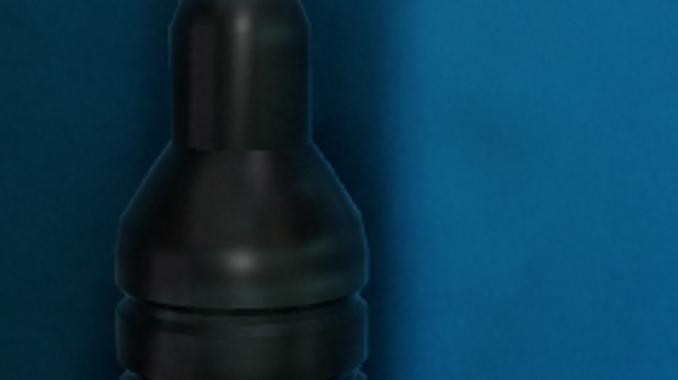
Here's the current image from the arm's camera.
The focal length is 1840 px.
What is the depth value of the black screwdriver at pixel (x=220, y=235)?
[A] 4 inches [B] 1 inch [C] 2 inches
A
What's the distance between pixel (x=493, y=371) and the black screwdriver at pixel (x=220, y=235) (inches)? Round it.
1 inch
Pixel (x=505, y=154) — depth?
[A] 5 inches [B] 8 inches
A
